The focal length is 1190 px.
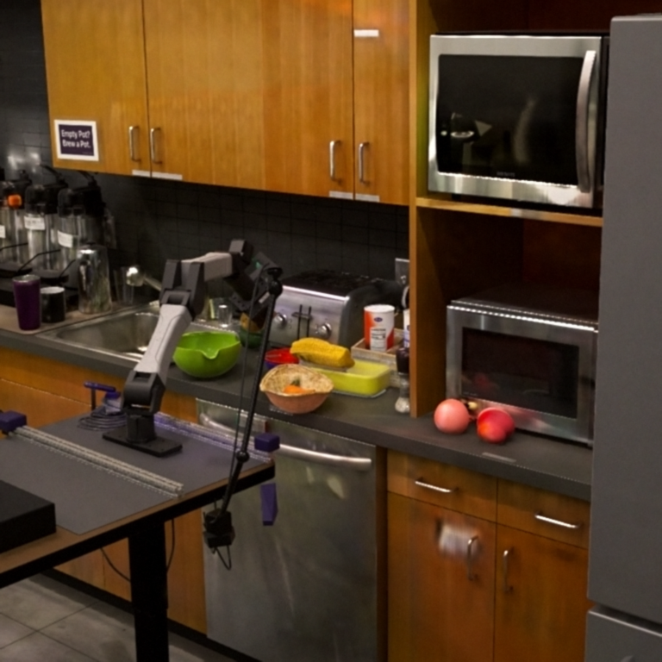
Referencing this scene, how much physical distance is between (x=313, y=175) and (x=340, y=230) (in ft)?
1.322

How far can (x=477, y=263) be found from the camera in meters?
2.917

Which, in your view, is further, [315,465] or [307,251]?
[307,251]

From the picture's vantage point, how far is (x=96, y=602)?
3.750m

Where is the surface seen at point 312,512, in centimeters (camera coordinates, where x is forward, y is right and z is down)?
(292.2, -4.6, 44.6)

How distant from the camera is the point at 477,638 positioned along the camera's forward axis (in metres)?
2.707

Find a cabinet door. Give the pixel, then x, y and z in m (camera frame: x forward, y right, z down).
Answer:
[294, 84], at (3.071, -0.095, -0.637)

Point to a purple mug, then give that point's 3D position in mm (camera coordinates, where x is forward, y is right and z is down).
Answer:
[26, 291], at (3597, -921, -119)

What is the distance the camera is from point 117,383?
3346mm

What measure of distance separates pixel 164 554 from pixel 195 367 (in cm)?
56.1

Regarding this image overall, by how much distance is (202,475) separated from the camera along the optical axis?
2.500 m

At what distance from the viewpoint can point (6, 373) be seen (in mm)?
3689

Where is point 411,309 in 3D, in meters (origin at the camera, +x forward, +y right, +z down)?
(2.751, 0.186, -0.051)

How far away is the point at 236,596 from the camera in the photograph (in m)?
3.171

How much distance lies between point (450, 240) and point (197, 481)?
33.04 inches

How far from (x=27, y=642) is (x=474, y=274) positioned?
1.746m

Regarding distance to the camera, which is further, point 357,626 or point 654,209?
point 357,626

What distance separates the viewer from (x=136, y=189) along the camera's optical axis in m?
3.999

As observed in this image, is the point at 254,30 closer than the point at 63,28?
Yes
